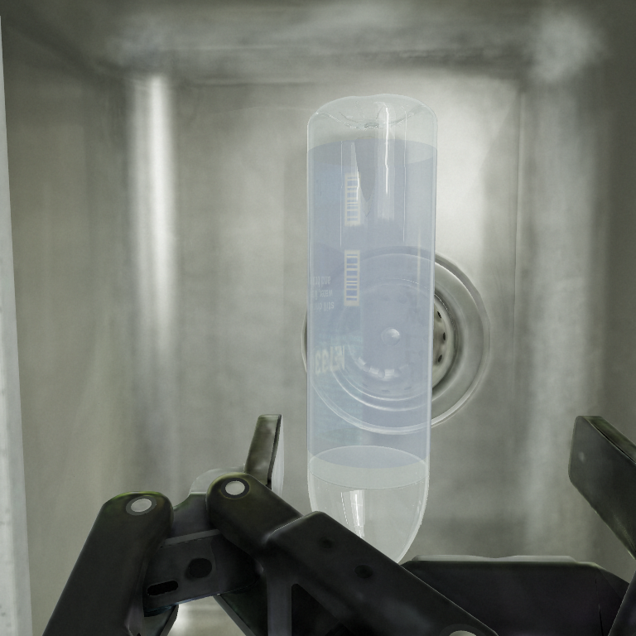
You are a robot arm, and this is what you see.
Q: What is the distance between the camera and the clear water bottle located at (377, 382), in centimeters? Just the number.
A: 27.2
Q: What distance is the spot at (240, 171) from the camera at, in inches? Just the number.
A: 13.1
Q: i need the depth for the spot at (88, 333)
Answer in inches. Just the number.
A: 11.4
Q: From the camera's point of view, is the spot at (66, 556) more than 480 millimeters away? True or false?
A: False
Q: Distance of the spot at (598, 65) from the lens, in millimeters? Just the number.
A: 300
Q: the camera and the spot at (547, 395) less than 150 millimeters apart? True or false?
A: False
